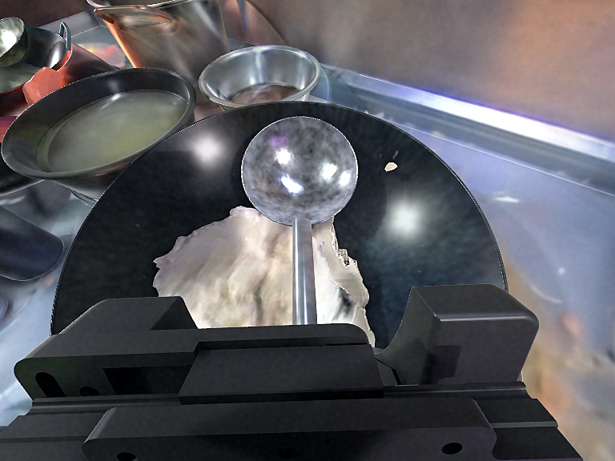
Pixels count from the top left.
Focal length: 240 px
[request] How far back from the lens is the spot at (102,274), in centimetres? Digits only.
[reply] 22.3
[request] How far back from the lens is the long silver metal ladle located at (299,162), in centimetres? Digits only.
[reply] 29.7
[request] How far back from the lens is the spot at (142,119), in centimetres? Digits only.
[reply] 41.8
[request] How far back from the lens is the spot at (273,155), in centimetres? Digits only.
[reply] 28.8
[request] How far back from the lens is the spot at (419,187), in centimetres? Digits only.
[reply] 26.4
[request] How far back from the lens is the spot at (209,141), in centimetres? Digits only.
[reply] 28.9
